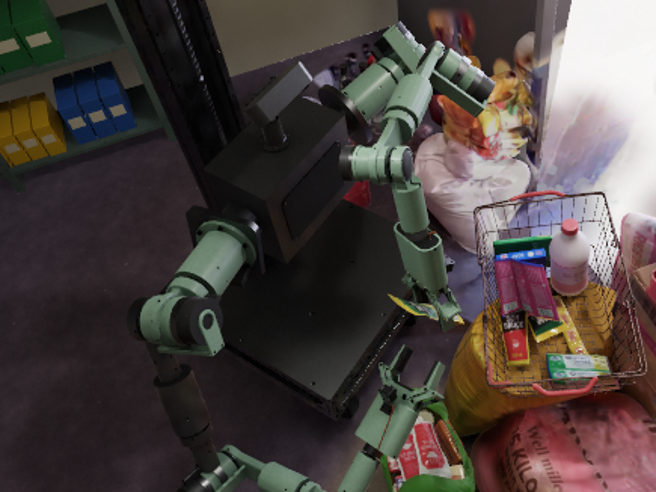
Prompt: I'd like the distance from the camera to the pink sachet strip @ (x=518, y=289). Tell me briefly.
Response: About 1.49 meters from the camera.

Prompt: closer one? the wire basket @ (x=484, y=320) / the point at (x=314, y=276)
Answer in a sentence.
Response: The wire basket @ (x=484, y=320) is nearer the lens.

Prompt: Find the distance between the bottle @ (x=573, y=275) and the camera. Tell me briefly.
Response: About 1.48 meters from the camera.

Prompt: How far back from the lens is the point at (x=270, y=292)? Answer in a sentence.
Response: It's roughly 1.77 meters from the lens.

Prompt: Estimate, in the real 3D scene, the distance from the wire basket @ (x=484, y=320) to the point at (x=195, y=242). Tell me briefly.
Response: Roughly 0.63 meters in a straight line.

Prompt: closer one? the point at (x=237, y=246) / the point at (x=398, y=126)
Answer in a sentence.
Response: The point at (x=398, y=126) sits closer.

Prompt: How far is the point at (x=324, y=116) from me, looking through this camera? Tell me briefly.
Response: Roughly 1.39 meters from the viewpoint.

